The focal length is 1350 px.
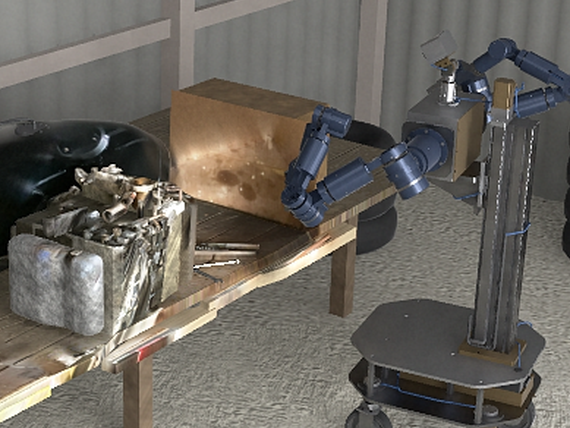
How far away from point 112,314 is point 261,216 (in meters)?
0.99

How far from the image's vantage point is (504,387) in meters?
4.42

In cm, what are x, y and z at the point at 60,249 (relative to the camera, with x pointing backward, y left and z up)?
(-368.5, 61.3, -9.8)

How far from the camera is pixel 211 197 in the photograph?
15.470 ft

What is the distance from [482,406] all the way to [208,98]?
137.1 centimetres

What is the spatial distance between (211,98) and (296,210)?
0.81 meters

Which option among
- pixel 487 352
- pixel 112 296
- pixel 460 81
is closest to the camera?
pixel 112 296

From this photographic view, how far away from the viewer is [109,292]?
372.7 centimetres

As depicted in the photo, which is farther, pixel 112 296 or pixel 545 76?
pixel 545 76

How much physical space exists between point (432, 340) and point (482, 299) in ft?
0.86

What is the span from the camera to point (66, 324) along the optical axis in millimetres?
3734

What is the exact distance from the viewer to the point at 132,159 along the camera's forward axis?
14.629ft

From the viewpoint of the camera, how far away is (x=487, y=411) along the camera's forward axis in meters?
4.35

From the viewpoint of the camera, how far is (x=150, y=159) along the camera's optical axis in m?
4.56

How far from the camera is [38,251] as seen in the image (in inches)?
145.25

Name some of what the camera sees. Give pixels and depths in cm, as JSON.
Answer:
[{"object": "engine block", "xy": [120, 271], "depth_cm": 370.3}]

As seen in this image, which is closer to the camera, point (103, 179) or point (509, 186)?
point (103, 179)

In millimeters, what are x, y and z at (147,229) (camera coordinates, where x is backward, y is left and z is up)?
(-3769, 385, -43)
